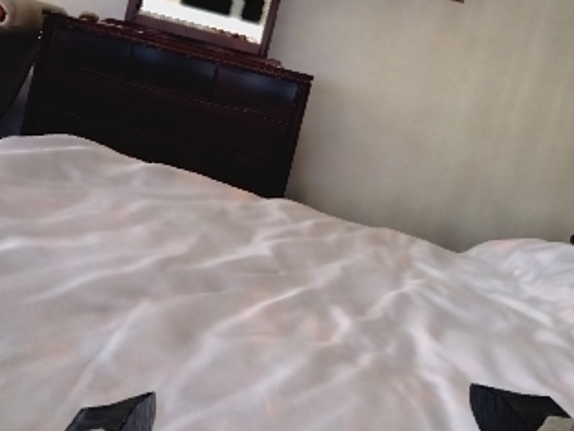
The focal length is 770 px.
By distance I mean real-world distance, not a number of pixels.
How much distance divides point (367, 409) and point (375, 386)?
65 mm

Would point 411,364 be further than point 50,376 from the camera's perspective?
Yes

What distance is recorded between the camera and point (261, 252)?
127.3 cm

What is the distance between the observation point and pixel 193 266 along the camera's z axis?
1.09 meters

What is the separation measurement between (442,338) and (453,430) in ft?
0.98

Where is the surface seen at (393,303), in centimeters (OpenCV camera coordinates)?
(16.9, 13.7, 122.1)

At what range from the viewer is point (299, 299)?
1085 millimetres

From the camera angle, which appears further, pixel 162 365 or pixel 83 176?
pixel 83 176

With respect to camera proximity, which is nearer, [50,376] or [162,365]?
[50,376]

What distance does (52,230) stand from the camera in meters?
1.14

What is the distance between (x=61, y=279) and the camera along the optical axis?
3.014ft

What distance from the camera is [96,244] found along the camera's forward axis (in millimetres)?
1106

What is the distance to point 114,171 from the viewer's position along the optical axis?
158.6cm

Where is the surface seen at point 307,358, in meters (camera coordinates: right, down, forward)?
(0.023, 0.157, 0.871)

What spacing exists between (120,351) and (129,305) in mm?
129

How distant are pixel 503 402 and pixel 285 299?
87.4 centimetres

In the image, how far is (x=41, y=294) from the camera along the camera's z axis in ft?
2.86

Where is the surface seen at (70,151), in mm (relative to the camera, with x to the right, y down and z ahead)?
(-443, -134, 1597)

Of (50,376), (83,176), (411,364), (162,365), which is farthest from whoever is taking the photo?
(83,176)

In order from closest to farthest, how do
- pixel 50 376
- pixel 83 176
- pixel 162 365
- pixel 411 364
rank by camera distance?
pixel 50 376, pixel 162 365, pixel 411 364, pixel 83 176

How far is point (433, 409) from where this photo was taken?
85.4 cm

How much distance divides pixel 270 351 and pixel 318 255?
1.713 ft

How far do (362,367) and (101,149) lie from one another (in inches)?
41.34
